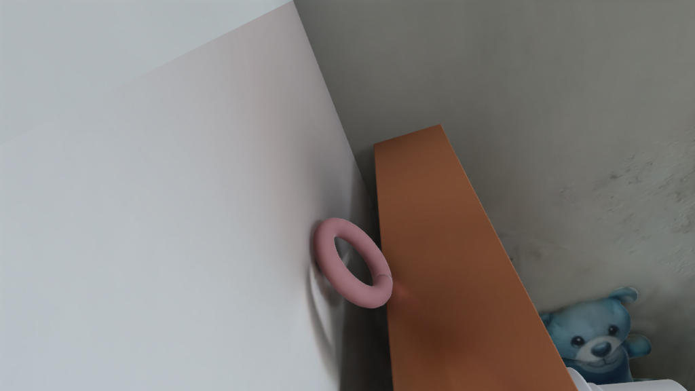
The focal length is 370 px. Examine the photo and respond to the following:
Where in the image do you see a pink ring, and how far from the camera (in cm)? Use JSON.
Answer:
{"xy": [333, 267], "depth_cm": 19.4}

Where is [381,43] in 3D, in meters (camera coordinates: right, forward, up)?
(0.033, 0.362, 0.148)

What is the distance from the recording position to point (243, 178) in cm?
15.2

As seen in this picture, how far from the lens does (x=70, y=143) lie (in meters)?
0.080

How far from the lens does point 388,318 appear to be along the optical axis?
0.213 meters

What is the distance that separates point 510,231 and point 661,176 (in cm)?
20.1

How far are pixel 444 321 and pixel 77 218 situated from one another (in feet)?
0.578

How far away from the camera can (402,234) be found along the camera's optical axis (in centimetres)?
27.2

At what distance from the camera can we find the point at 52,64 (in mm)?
81

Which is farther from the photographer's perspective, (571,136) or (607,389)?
(571,136)

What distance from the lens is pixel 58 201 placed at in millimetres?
74

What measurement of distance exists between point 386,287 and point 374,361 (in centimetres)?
8.9

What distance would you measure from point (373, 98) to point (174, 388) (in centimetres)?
34.2

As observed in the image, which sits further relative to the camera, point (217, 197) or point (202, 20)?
point (202, 20)

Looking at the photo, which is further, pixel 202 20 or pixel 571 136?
pixel 571 136

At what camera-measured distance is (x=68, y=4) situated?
0.090 meters

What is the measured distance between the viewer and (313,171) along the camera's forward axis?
25.3cm

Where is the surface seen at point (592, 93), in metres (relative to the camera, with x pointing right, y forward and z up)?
(0.271, 0.412, 0.113)
